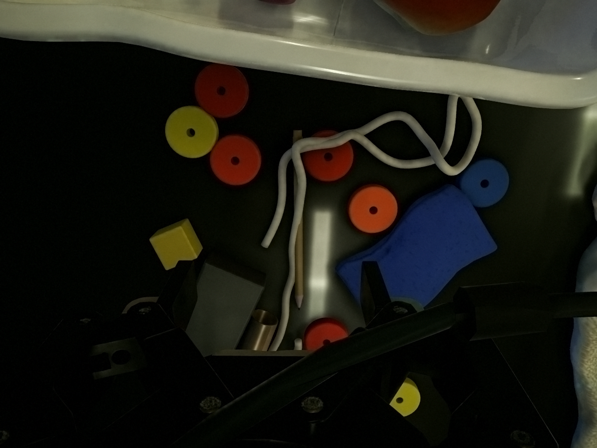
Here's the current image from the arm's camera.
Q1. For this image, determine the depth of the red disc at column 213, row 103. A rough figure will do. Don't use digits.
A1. Twelve inches

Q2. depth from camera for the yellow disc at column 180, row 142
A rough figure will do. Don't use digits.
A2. Twelve inches

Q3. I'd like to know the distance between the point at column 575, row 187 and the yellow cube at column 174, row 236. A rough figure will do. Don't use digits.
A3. Twelve inches

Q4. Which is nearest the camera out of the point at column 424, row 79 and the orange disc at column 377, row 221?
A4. The point at column 424, row 79

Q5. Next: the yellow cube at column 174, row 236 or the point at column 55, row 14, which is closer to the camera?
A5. The point at column 55, row 14

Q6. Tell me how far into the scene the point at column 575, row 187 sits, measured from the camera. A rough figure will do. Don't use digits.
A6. Thirteen inches

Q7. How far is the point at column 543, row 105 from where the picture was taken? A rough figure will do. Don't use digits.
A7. Nine inches

